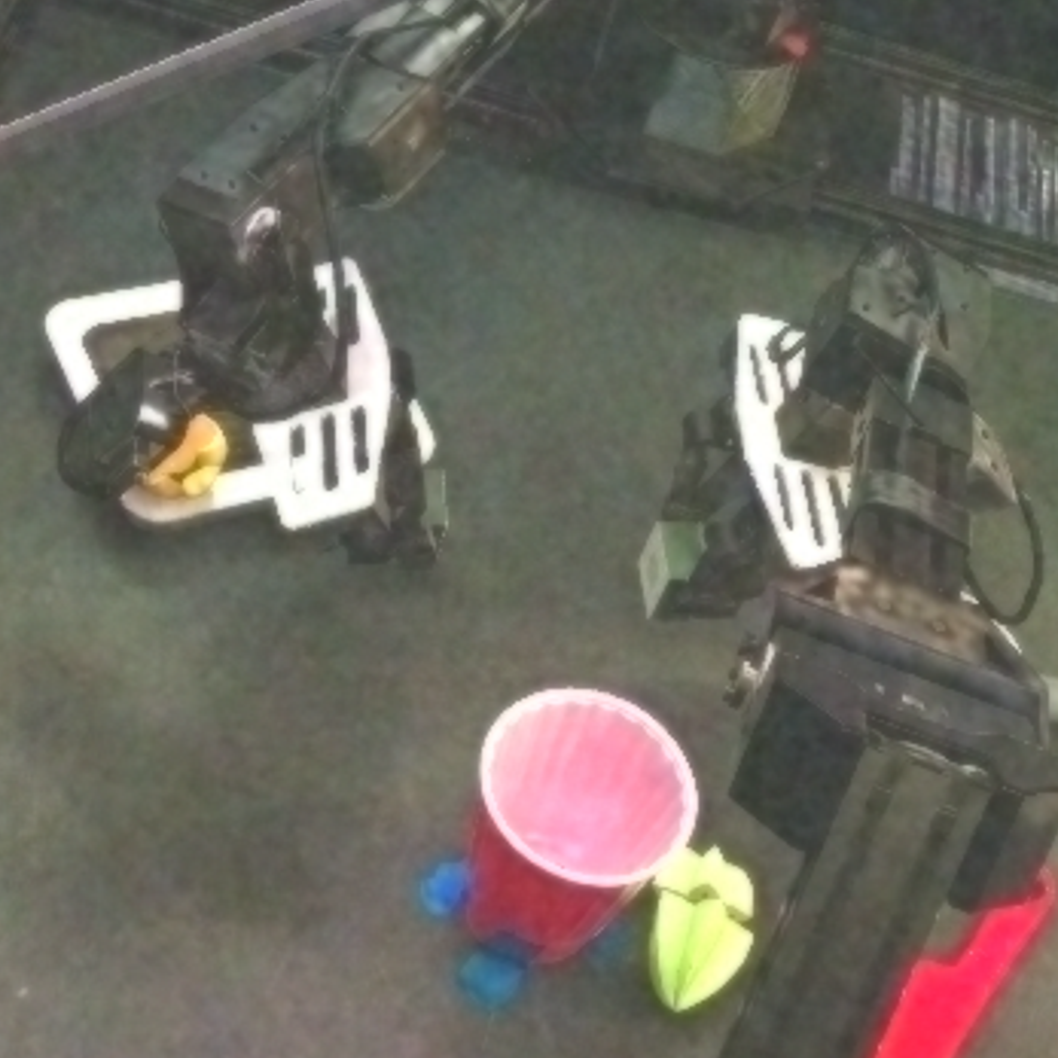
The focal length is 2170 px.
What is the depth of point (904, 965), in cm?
64.1
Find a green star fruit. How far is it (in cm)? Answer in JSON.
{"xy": [699, 965], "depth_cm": 100.6}
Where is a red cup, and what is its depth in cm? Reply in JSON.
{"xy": [550, 824], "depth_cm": 105.1}
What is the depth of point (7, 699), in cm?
103.8
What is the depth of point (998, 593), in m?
1.262
